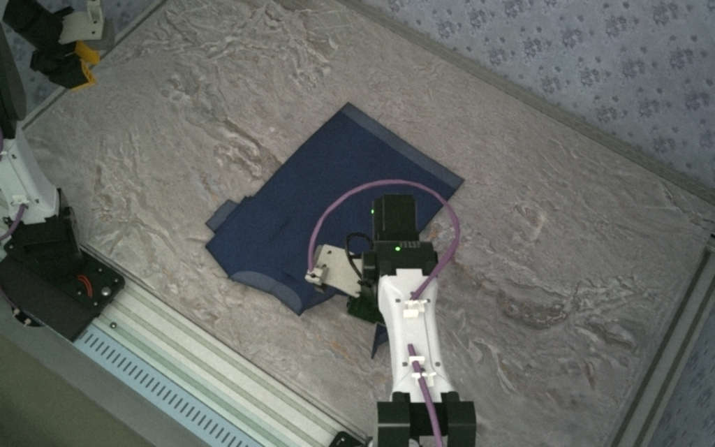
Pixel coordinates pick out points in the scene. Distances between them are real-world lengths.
Q1. distance from point (539, 332) to point (96, 316)? Use a full sentence.
A1. A string stretched from point (539, 332) to point (96, 316) would measure 0.71 metres.

Q2. What's the distance to point (321, 258) from the camera position? Use a full sentence.
A2. Point (321, 258) has a depth from the camera of 1.03 metres.

Q3. Depth of point (128, 133) from the viewer? Use a full sentence.
A3. The z-distance from the camera to point (128, 133) is 1.36 metres.

Q4. What is the Euclidean distance between point (128, 133) and point (321, 258)? Use a full sentence.
A4. The real-world distance between point (128, 133) and point (321, 258) is approximately 0.53 metres.

Q5. For this image, determine the depth of point (539, 332). Use a full sentence.
A5. The camera sees point (539, 332) at a depth of 1.23 metres.

Q6. What's the z-distance of point (96, 316) from the camera? Use a full sentence.
A6. The distance between the lens and point (96, 316) is 1.20 metres.

Q7. So is point (98, 239) further from the camera than 0.71 metres, would you say? Yes or no?
A7. yes

